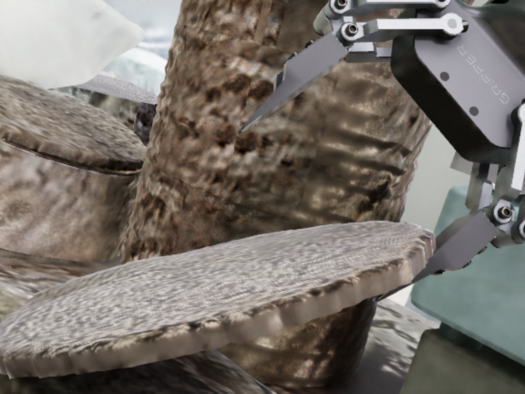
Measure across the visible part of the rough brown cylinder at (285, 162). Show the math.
True size ≈ 18.6 cm
Endpoints: (152, 126), (406, 196)
Size in the image = sqrt((406 - 152)^2 + (196 - 126)^2) = 263 px
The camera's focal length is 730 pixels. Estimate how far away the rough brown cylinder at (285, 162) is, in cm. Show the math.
Depth = focal length * true size / size in the image = 730 * 18.6 / 263 = 51.6 cm
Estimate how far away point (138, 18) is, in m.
1.481
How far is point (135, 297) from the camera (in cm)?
32.3
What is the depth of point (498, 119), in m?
0.324
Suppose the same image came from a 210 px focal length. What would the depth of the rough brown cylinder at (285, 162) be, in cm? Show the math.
Depth = focal length * true size / size in the image = 210 * 18.6 / 263 = 14.9 cm
